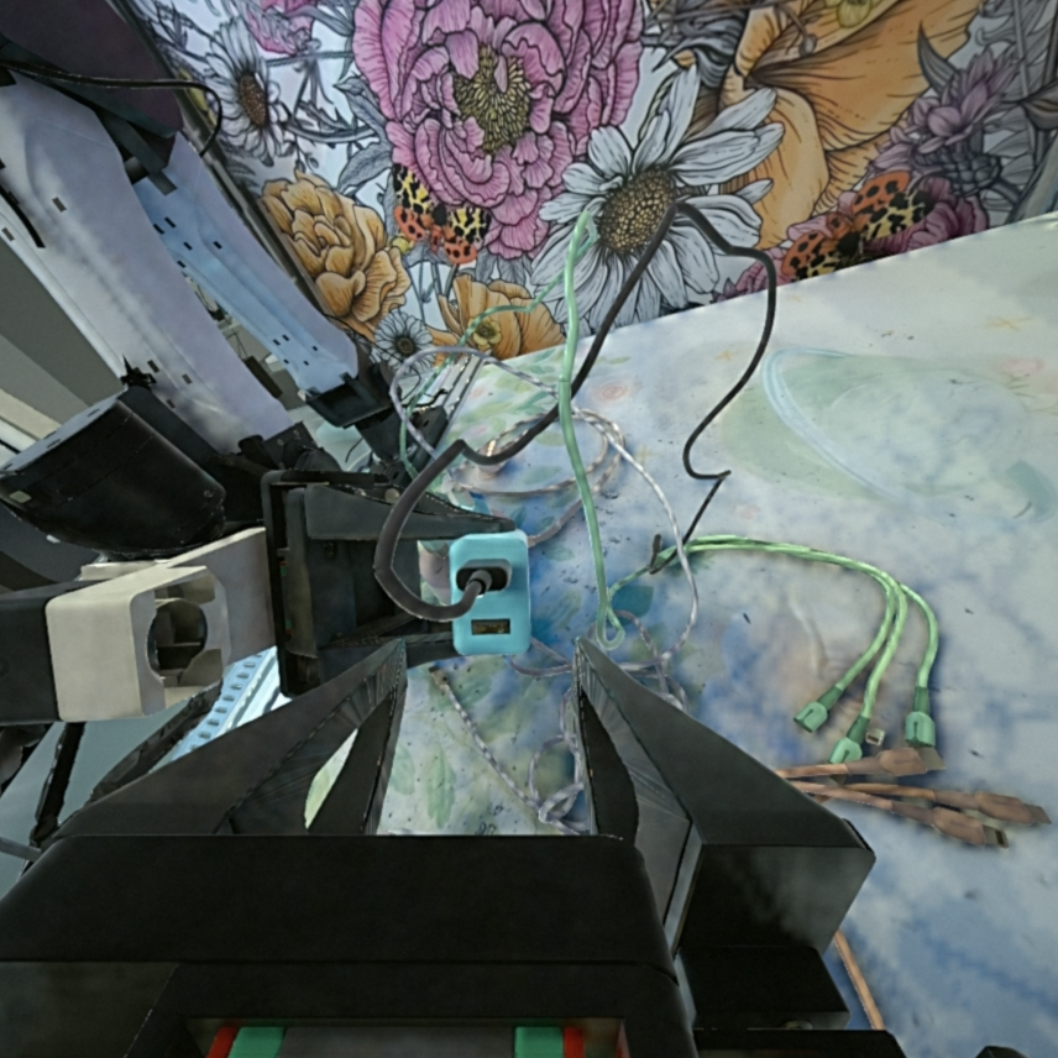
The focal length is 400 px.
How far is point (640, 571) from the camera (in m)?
0.28
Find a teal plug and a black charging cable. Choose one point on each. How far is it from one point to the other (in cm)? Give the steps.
Teal plug: pixel (504, 612), depth ≈ 13.3 cm
Black charging cable: pixel (639, 271), depth ≈ 11.9 cm
Gap in the image plane ≈ 11.2 cm
Depth gap = 13.3 - 11.9 = 1.4 cm
Distance = sqrt(gap in the image plane^2 + depth gap^2) = sqrt(11.2^2 + 1.4^2) = 11.3 cm
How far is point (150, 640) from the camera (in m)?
0.10
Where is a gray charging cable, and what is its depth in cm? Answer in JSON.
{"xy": [574, 826], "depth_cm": 21.6}
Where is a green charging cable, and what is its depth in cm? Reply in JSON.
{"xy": [600, 575], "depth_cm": 15.3}
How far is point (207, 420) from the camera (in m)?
0.24
